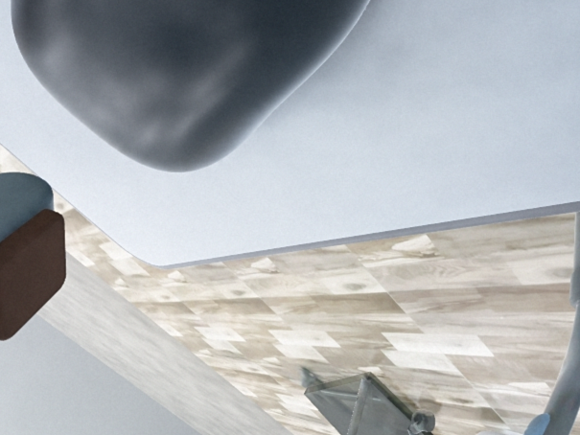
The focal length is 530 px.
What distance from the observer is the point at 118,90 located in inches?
3.88

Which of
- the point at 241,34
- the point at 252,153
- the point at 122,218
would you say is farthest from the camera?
the point at 122,218

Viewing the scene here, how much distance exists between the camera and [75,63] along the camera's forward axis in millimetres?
99

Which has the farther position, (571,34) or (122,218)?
(122,218)

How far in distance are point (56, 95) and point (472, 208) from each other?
9.8cm

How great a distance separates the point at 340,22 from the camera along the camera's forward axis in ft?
0.282

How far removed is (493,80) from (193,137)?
0.192 feet

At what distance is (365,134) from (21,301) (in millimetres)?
80

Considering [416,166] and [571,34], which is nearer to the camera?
[571,34]

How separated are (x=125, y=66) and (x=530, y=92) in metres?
0.073

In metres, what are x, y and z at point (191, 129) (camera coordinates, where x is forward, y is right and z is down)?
(0.102, -0.019, -0.017)

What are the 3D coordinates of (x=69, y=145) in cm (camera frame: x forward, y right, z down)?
(21.4, -8.8, -2.9)

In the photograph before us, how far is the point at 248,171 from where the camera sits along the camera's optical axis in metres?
0.164

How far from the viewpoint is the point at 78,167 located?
22.7cm

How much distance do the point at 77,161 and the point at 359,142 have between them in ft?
0.459

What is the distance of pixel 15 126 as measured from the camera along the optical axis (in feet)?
0.742

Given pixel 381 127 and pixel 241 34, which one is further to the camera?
pixel 381 127

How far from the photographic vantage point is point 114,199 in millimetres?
234

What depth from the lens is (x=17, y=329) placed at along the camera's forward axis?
9.5cm

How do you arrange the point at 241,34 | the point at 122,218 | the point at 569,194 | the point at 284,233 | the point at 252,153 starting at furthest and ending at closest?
the point at 122,218, the point at 284,233, the point at 252,153, the point at 569,194, the point at 241,34

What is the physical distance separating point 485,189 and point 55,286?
0.094 metres

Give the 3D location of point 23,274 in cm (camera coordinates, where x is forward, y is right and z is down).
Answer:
(9.1, -4.5, 1.0)

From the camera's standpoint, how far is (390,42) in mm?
104
